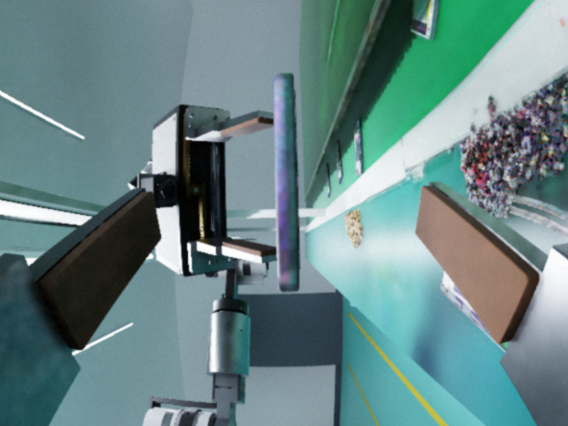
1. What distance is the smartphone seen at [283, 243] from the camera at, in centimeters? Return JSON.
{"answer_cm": 9.9}
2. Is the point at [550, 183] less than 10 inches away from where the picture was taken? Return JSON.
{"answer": true}
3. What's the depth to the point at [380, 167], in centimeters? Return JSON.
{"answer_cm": 58.6}
